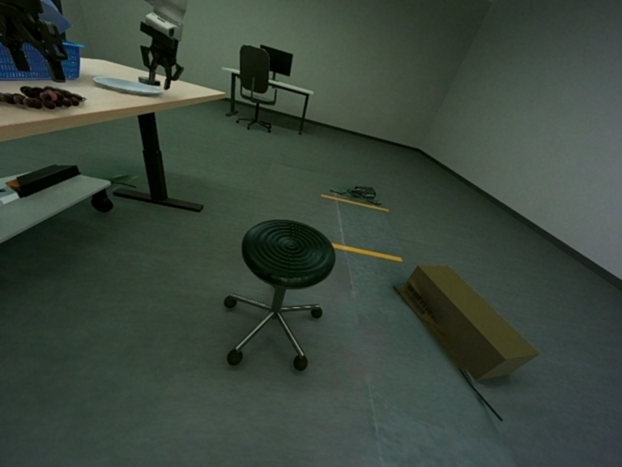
Pick the farther one: the white plate seen at (117, 83) or the stool seen at (270, 260).
white plate
Give the depth of the point at (16, 34) relative to the camera. In centimeters, please. Just the number.
44.7
please estimate depth for the point at (172, 7)
In centimeters, please. Just the number.
71.6
Pick the farther one: the point at (70, 104) or the point at (76, 86).
point at (76, 86)
Looking at this photo, what's the depth of the point at (280, 315)? In centimeters, please. Just the number.
94.0
The point at (47, 126) or the point at (62, 29), which one's closer?
point at (47, 126)
how far is the stool seen at (270, 260) from the point at (172, 7) in real life
In centimeters, please. Just the number.
86.8
